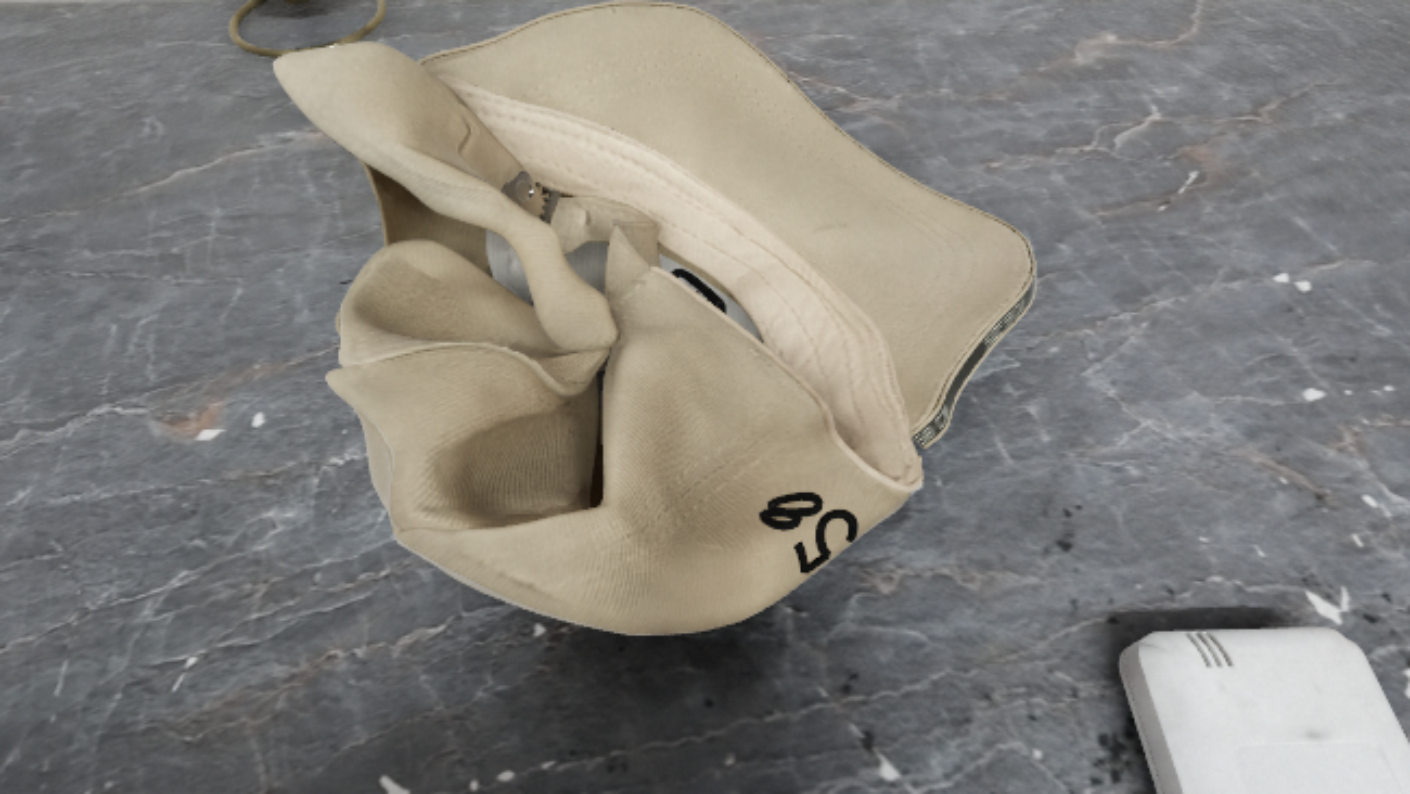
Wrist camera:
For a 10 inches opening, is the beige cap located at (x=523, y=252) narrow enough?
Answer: Yes.
